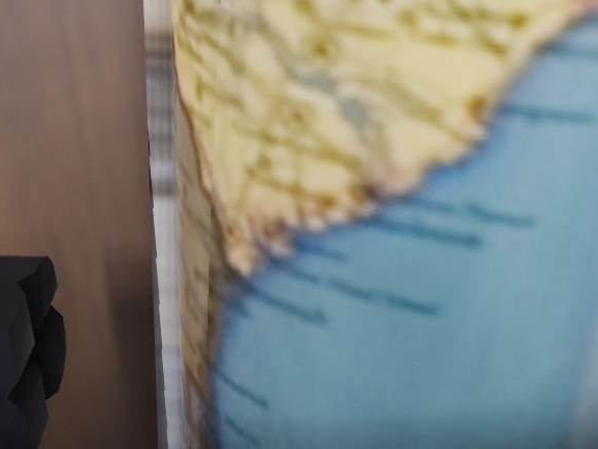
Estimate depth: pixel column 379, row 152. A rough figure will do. 0.08m
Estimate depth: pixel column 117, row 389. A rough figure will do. 0.17m
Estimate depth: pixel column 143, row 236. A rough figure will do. 0.15m
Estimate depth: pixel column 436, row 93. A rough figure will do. 0.08m
